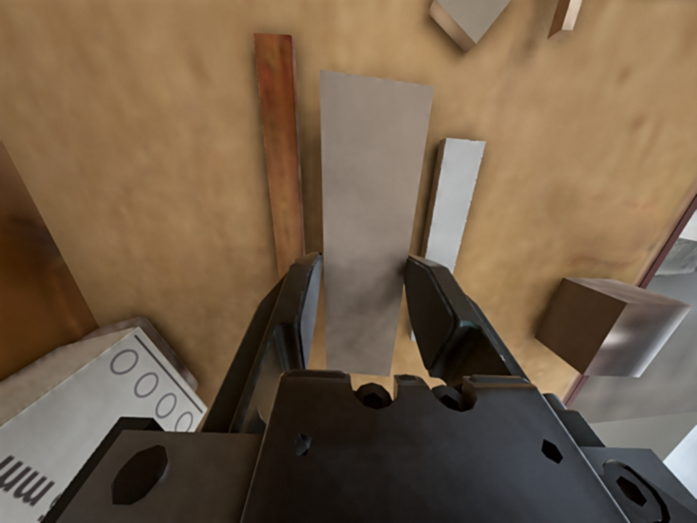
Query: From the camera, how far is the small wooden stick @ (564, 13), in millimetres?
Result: It's roughly 83 mm from the lens.
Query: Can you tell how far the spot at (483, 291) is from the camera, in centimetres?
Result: Roughly 14.7 cm.
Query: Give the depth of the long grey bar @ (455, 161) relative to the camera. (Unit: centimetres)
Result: 10.7 cm or so.
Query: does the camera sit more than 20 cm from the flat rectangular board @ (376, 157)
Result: no
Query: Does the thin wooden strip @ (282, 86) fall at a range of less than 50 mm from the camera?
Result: no
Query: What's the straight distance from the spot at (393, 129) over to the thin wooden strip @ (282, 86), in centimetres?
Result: 5.6 cm
